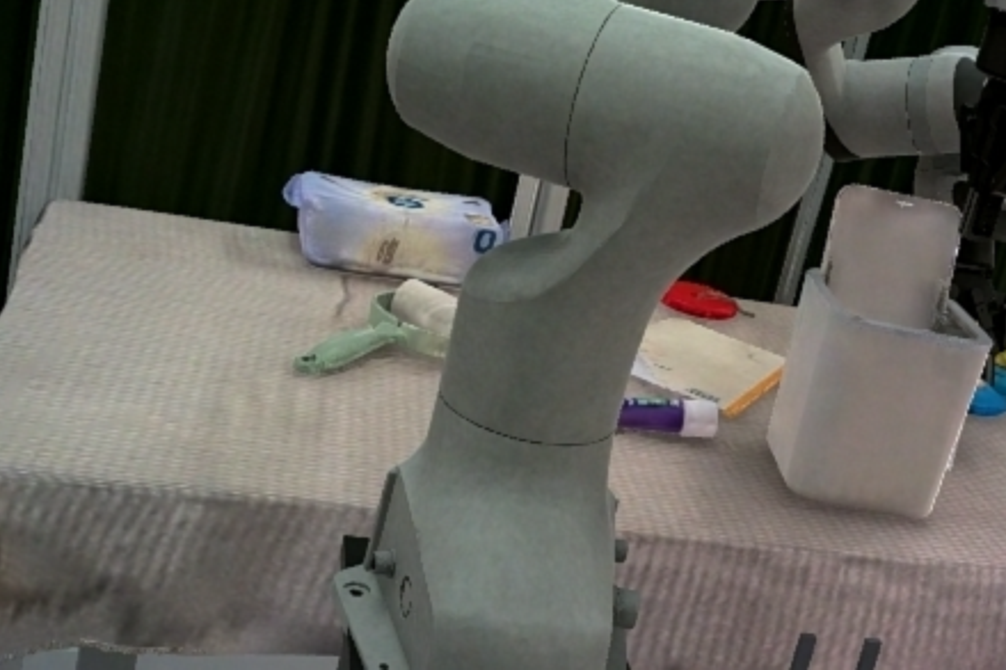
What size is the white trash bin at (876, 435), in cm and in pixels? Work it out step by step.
Physical size ≈ 27.8 cm
Opposite edges: (850, 507), (925, 199)
Size in pixels = √((925 − 850)² + (507 − 199)²) = 317 px
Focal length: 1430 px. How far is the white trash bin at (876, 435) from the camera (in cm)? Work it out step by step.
Distance from the camera = focal length × physical size / size in pixels = 1430 × 27.8 / 317 = 125.4 cm
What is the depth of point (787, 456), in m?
1.205
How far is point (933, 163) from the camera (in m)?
1.431
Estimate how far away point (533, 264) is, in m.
0.802
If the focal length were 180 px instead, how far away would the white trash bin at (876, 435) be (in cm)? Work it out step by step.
Distance from the camera = focal length × physical size / size in pixels = 180 × 27.8 / 317 = 15.8 cm
